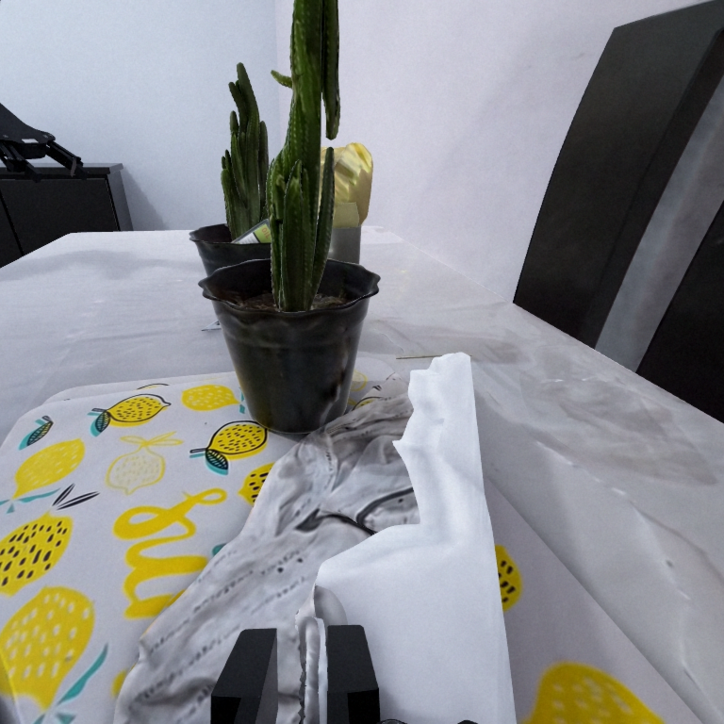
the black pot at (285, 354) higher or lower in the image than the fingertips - higher
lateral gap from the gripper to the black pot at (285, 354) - 2.0 centimetres to the left
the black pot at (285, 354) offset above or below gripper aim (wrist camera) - 8.7 centimetres up
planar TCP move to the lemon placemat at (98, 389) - 18.7 centimetres to the left, 7.3 centimetres up
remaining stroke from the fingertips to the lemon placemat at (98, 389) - 23.6 centimetres
